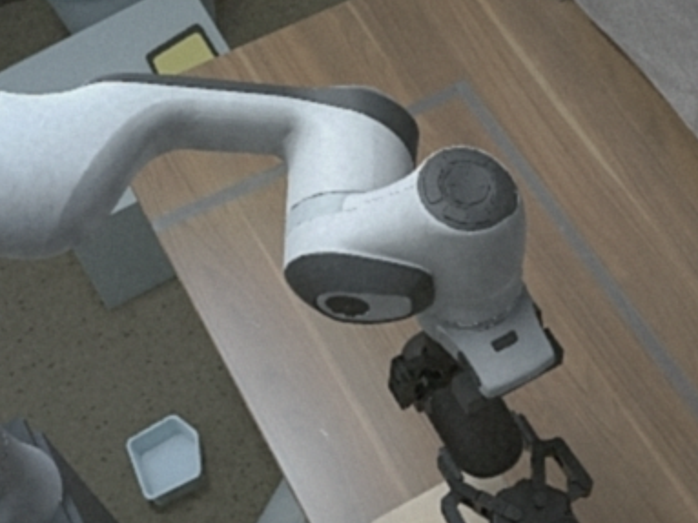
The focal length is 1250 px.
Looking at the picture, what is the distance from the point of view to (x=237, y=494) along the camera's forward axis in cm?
238.7

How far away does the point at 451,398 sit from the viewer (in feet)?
3.83

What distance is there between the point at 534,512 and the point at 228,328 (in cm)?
57.3

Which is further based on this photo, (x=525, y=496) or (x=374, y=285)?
(x=525, y=496)

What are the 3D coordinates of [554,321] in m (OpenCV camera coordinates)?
(0.257, 0.075, 1.541)

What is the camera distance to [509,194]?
2.853ft

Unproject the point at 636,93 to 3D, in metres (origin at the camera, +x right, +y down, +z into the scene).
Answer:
(0.396, -0.231, 1.700)

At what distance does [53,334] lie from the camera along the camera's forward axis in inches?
102.30

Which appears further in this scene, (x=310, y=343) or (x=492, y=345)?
(x=310, y=343)

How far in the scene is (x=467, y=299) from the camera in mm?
921

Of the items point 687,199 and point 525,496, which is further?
point 687,199

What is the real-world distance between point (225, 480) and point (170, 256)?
34.37 inches

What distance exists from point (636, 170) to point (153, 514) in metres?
1.22

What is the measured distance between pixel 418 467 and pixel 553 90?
0.58 m

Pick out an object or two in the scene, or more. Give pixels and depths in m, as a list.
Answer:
- tub [166,441]: 2.452 m

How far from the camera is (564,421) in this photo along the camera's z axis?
4.835ft

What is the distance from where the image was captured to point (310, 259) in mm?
893

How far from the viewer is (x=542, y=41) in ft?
5.78
